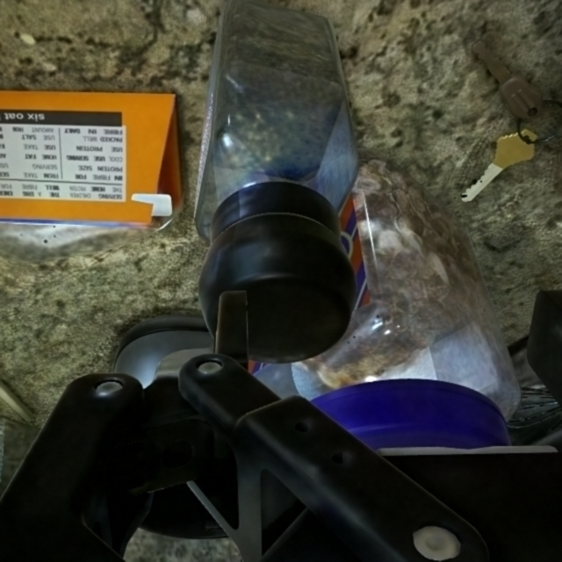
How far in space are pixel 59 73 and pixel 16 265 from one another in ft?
0.514

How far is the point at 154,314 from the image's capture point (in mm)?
462

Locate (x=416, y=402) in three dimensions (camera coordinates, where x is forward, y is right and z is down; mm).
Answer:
(254, 56, 51)

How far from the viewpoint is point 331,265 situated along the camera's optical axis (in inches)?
7.31

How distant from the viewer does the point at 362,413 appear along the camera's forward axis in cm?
25.4

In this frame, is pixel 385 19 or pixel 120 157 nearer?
pixel 385 19

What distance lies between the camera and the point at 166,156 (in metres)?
0.330

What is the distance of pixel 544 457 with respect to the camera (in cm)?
9.5

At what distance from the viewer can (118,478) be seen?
4.36 inches

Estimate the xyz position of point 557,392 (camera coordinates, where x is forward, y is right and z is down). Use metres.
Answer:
(0.150, 0.068, 0.027)

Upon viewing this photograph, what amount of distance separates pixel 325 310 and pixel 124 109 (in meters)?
0.193

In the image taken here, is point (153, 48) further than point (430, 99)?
No

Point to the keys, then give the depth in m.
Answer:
(509, 146), 0.354 m

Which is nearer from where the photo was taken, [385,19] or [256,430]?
[256,430]

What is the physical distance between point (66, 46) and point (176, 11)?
6.0 cm

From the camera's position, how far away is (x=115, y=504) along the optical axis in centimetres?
11.4

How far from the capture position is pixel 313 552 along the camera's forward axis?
7.8cm

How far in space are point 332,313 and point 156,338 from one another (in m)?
0.282
